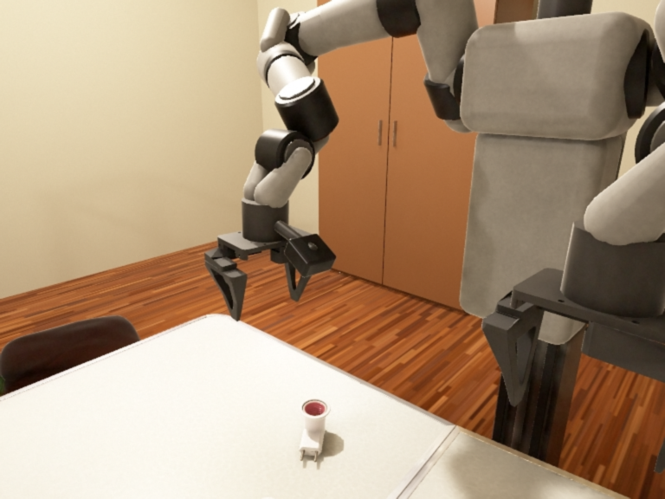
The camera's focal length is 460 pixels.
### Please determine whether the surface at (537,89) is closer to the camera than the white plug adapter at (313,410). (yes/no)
yes

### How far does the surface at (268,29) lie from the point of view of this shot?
about 69.9 centimetres

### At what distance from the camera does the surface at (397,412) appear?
about 74.7 centimetres

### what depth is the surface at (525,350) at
about 34.8 centimetres

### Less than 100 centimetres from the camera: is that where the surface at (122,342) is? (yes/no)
no

